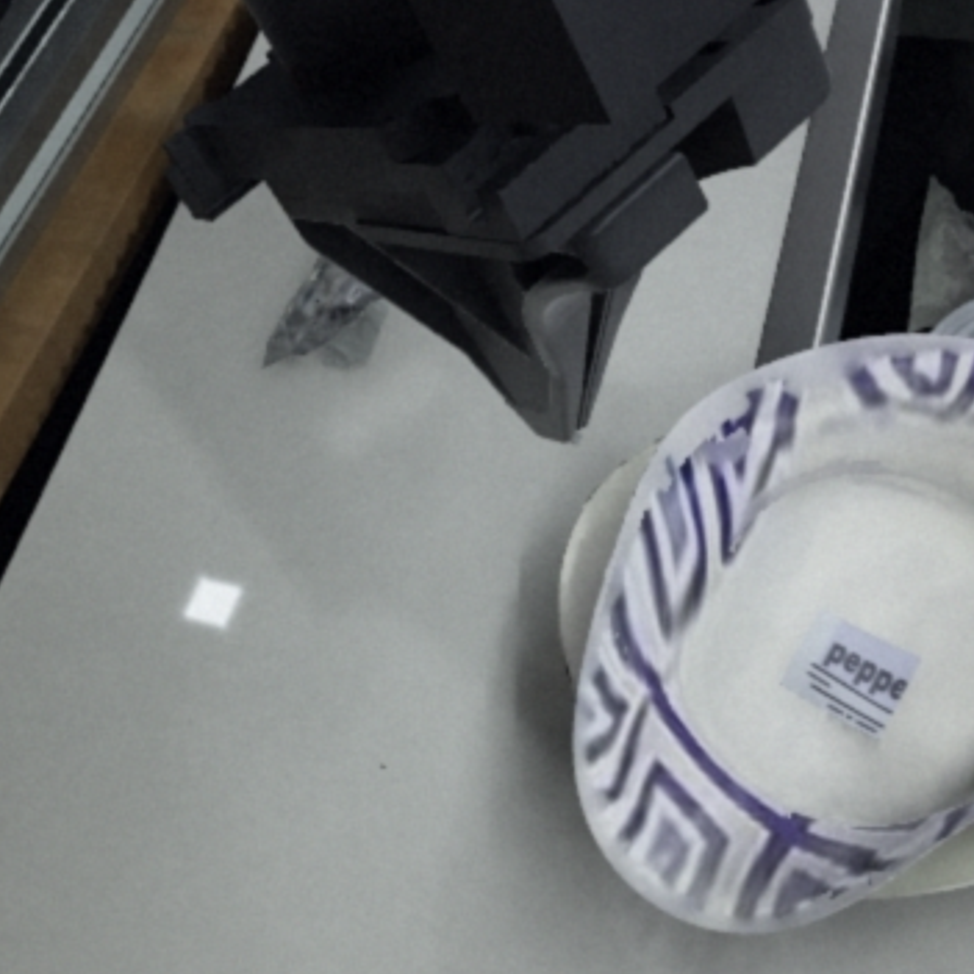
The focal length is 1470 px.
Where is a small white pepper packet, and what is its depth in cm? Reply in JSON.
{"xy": [839, 664], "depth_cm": 37.1}
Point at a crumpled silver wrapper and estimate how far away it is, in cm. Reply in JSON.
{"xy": [351, 301], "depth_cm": 47.1}
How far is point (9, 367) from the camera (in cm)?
62.6
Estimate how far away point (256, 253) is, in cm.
49.5
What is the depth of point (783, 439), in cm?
38.5
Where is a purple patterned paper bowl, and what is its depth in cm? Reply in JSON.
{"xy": [858, 459], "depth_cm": 38.9}
